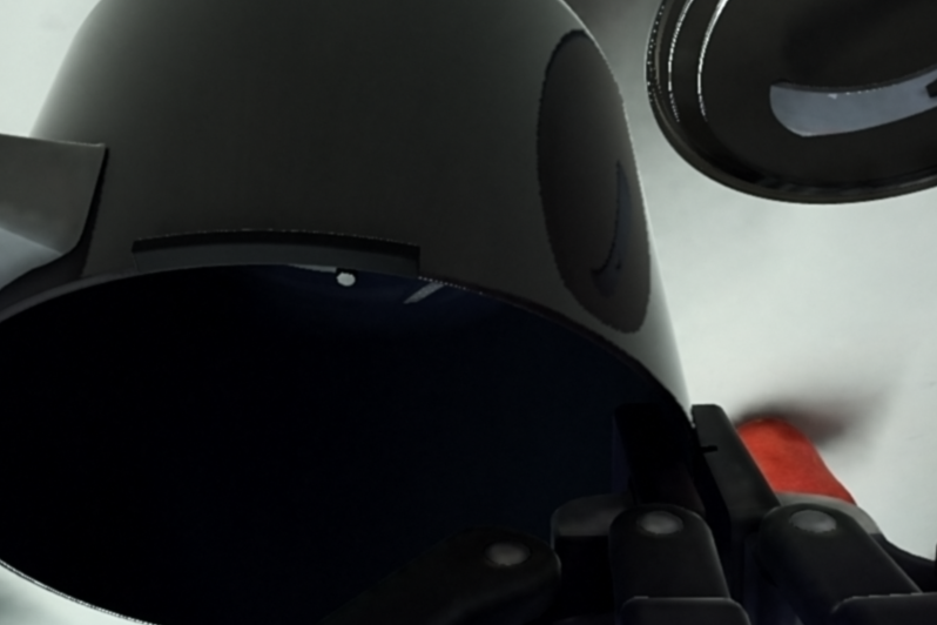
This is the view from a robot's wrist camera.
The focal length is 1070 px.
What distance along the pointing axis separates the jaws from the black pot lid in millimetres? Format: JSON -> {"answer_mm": 57}
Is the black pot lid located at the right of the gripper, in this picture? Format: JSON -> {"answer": true}
